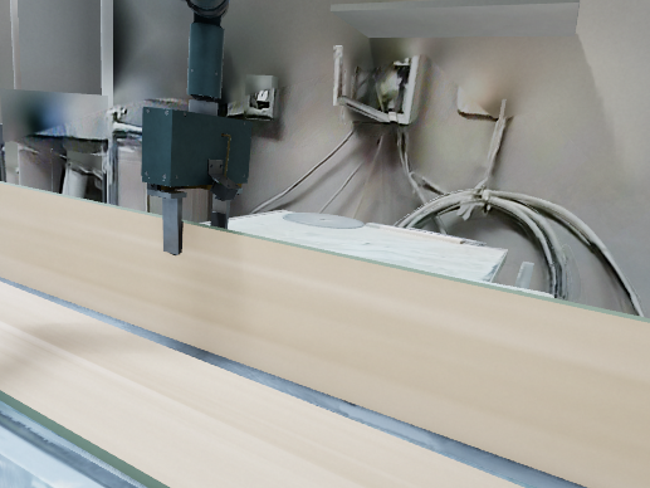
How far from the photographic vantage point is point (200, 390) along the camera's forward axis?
1.570 ft

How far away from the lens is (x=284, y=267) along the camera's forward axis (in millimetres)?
518

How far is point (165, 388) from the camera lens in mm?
476

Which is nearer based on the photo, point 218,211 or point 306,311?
point 306,311

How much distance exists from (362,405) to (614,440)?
0.229 metres

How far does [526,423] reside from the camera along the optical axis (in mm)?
430

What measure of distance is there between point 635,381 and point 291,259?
13.09 inches

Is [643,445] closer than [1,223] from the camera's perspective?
Yes

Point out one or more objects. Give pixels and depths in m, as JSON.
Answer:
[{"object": "light wooden plank", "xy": [467, 349], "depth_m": 0.443}]

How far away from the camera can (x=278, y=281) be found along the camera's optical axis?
1.720ft

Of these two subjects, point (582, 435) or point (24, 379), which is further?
point (24, 379)

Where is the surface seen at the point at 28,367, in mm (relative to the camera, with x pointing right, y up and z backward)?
(-316, -132, -484)

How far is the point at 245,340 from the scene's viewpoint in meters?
0.557

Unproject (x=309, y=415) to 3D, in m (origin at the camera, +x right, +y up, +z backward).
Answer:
(-0.015, -0.170, -0.457)

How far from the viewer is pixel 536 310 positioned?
412 mm

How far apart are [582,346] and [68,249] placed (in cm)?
66.5

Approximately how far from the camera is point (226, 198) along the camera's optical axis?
0.561 metres

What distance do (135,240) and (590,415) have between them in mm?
548
